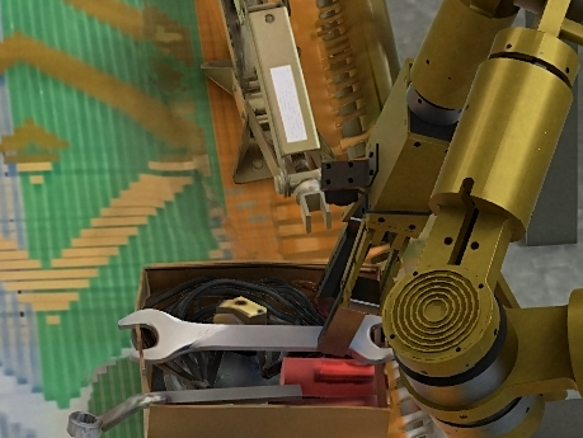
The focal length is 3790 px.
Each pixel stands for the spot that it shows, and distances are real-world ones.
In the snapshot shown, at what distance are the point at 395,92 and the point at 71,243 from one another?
0.423m

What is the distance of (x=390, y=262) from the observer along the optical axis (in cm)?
272.4

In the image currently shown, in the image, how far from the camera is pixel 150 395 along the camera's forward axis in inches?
109.30

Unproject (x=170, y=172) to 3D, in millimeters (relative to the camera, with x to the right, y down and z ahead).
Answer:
(-98, -38, 3080)

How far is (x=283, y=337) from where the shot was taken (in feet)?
9.244

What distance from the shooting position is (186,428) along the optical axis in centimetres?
278.7

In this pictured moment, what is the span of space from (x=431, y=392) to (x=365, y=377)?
1.122ft

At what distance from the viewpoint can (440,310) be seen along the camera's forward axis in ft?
8.018

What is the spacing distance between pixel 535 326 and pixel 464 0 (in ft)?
0.771

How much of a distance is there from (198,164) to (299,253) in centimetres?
13.5

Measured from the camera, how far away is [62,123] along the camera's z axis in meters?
3.103

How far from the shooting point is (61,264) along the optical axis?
2.993 metres

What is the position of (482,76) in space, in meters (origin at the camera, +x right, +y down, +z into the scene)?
(0.126, -0.094, 2.500)

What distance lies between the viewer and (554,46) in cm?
250.0
